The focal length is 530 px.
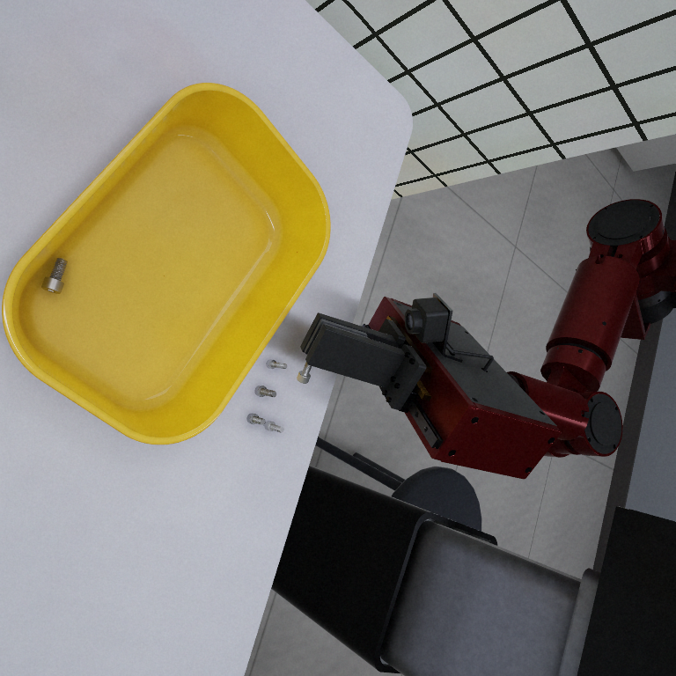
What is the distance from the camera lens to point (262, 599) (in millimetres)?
500

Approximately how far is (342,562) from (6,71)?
0.558 m

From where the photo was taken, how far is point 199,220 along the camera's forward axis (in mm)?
441

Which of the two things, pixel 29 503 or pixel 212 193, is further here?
pixel 212 193

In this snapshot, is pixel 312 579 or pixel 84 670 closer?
pixel 84 670

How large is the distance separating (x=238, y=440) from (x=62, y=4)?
35.7cm

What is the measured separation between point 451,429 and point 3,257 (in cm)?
31.6

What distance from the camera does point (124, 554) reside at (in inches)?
16.47

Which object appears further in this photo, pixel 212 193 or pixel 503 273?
pixel 503 273

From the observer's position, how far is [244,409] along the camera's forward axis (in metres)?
0.479

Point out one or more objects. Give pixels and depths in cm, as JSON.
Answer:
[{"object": "silver screw", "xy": [52, 285], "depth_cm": 36.4}, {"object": "yellow plastic tray", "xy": [157, 338], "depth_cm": 42.3}]

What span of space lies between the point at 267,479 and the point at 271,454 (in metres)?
0.023

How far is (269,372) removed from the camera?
0.494m

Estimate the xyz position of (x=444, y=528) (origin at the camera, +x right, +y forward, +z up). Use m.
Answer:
(0.112, 0.564, -0.201)

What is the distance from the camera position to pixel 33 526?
378 millimetres

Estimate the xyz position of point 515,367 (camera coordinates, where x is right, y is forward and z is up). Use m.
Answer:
(0.678, 2.040, -0.113)

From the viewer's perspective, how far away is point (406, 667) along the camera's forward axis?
0.518m

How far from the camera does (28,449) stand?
374 mm
